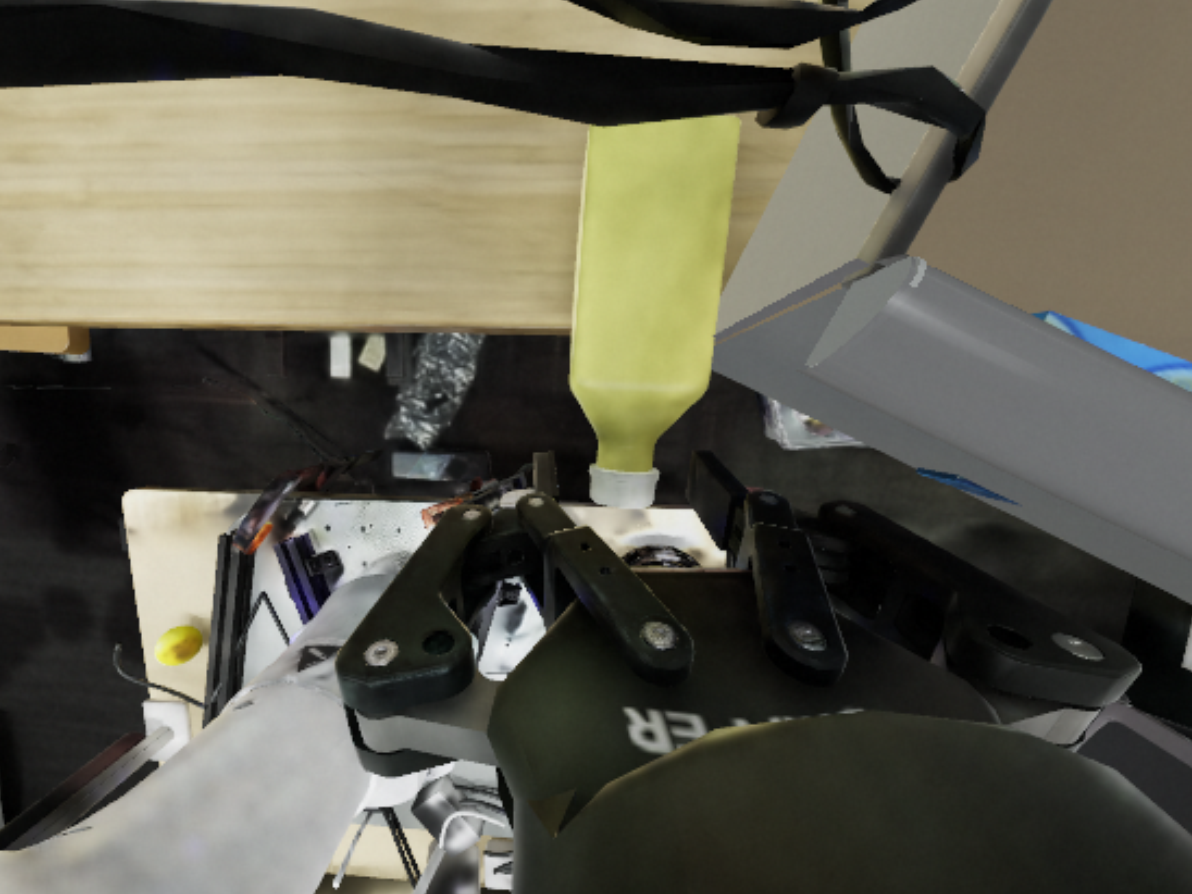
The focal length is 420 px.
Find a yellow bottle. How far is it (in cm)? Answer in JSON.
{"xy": [636, 185], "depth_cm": 13.8}
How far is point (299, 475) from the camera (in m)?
0.445
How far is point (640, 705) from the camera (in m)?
0.067
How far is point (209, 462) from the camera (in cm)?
131.4
